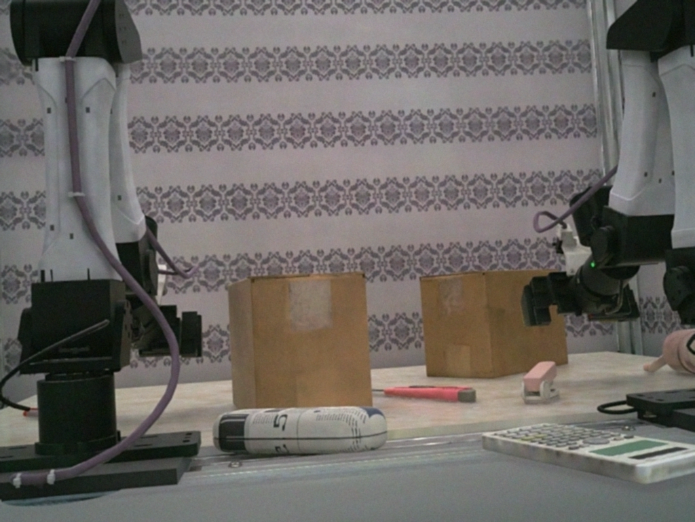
From the lens, the white calculator at column 612, row 462 is about 519 mm away.
Comparing how far point column 46, row 296 and point column 300, row 160 are from the camera, the farther is point column 300, row 160.
Of the pink utility knife at column 419, row 393 and point column 524, row 135, the one in front from the camera's view is the pink utility knife at column 419, row 393.
From point column 524, row 135 to the pink utility knife at column 419, row 393 it is 754 mm.
